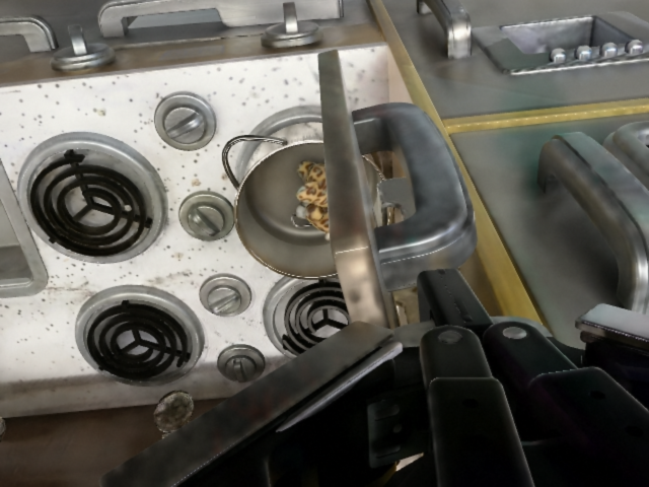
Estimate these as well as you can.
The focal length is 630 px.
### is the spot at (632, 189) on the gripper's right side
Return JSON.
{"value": true}

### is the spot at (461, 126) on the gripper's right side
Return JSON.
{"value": true}

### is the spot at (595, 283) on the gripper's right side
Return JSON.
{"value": true}

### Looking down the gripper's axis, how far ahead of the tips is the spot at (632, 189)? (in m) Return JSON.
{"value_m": 0.063}

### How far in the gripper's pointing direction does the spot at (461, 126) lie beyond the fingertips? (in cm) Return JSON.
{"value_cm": 20.7}

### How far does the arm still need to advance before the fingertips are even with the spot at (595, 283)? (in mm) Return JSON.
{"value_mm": 58}

